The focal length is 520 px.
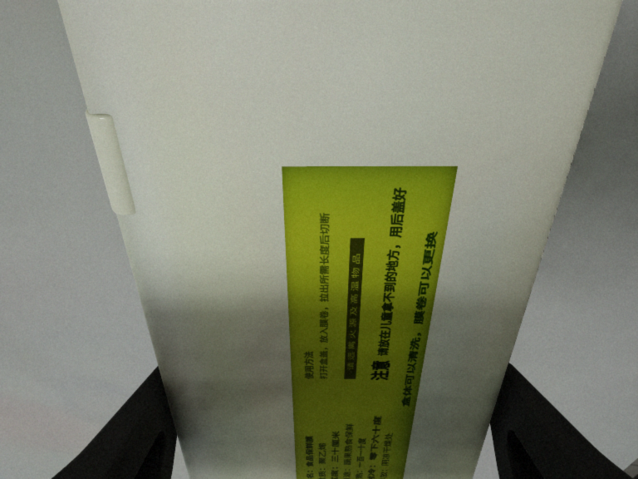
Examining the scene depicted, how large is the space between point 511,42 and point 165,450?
0.107 meters

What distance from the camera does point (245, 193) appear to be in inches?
3.39

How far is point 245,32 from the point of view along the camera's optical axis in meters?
0.071

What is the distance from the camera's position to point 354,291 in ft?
0.323

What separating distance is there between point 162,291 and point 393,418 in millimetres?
62

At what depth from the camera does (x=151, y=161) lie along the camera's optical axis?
0.271 ft

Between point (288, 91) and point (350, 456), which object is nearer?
point (288, 91)

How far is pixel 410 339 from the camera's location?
106 millimetres

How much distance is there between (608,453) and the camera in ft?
0.941

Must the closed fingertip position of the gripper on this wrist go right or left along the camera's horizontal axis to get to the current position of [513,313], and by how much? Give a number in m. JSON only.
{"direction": "right", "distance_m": 0.035}

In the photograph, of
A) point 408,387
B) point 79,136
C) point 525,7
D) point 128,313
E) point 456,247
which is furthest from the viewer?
point 128,313

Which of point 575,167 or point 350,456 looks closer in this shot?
point 350,456

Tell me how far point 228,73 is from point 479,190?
0.144 feet

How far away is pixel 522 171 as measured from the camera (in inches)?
3.30

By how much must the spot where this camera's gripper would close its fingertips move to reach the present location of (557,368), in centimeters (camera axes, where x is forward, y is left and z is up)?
(11.8, -10.9, -2.7)

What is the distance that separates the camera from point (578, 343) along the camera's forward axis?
23.6 centimetres

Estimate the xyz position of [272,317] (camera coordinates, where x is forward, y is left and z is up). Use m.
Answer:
(0.103, 0.009, -0.015)

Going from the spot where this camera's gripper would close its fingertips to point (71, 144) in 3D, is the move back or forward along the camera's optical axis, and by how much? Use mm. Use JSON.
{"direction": "forward", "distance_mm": 53}

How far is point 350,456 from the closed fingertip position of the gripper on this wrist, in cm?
2.1

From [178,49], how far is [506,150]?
0.169 ft

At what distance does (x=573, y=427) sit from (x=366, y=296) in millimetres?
47

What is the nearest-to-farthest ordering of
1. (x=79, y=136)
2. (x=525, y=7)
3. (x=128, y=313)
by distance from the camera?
(x=525, y=7) < (x=79, y=136) < (x=128, y=313)

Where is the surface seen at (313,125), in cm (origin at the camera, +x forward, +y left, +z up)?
(7.9, 0.1, 1.7)

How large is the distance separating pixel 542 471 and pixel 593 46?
0.077 meters

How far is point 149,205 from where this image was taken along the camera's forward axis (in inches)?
3.44

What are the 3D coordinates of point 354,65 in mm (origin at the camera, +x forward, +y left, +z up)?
(74, -5, 25)

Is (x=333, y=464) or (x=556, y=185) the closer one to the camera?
(x=556, y=185)
